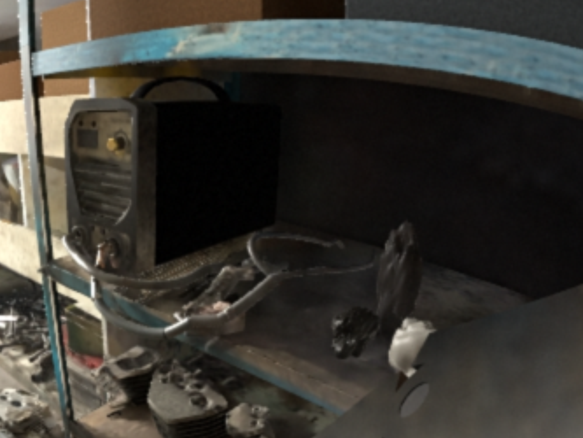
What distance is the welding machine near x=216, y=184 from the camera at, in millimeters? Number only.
748
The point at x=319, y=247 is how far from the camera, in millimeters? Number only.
877
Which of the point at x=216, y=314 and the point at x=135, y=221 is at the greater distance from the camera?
point at x=135, y=221
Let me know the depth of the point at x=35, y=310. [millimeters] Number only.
1433
